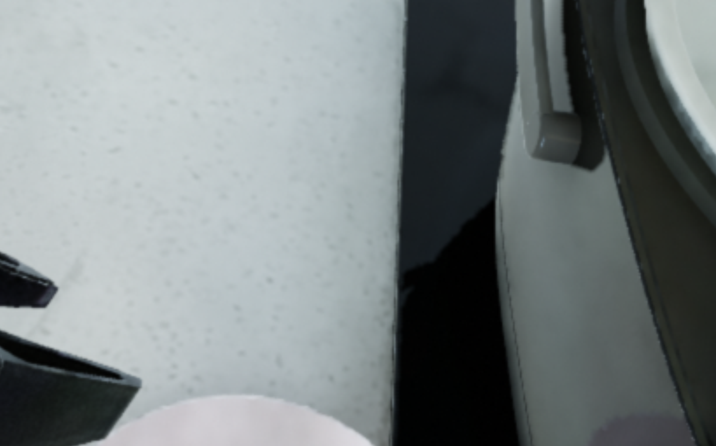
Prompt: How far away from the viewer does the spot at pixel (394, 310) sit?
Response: 43.0cm

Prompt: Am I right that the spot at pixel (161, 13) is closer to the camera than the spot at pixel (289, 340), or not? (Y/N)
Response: N

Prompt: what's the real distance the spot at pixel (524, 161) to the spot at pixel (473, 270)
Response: 9.8cm

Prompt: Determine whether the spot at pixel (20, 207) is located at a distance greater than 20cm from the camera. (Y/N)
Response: Y

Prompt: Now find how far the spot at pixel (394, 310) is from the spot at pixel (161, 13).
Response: 18.4cm

